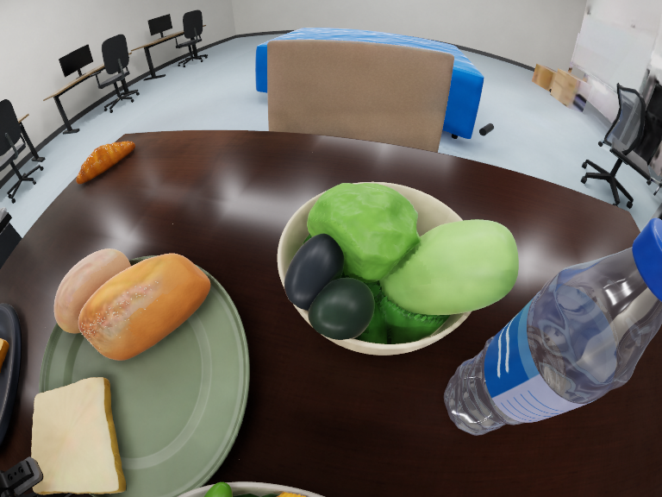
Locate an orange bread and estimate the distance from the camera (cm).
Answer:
[152,285], 20.2 cm

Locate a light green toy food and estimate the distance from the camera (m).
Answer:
[474, 273], 0.161 m

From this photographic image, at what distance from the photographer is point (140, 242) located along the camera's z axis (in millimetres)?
321

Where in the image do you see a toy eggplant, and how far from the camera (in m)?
(317, 261), 0.197 m

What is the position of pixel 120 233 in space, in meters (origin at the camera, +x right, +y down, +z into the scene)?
(-0.303, -0.022, 0.334)

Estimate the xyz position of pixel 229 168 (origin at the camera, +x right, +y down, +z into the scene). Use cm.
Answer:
(-15.8, -12.5, 41.7)

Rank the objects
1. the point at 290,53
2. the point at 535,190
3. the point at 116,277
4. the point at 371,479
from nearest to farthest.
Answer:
the point at 371,479, the point at 116,277, the point at 535,190, the point at 290,53

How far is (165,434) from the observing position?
176 millimetres

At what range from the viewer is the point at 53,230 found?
13.68 inches

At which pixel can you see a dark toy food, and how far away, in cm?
(347,303), 17.5 cm

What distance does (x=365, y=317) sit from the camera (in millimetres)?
178

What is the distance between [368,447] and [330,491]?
0.152 feet

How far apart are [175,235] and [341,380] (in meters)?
0.264

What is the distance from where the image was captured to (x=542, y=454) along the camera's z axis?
0.155 m

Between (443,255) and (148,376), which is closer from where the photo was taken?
(443,255)

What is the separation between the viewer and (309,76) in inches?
28.20

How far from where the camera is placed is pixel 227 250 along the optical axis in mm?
310

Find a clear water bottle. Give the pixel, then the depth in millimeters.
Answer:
[575, 355], 74 millimeters

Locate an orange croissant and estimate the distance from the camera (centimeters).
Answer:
[106,156], 43.6 centimeters

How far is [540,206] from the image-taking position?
35.6 centimetres

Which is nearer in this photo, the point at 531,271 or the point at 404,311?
the point at 404,311

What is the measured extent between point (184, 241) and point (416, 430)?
1.054 ft

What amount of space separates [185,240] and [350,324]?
0.251 m
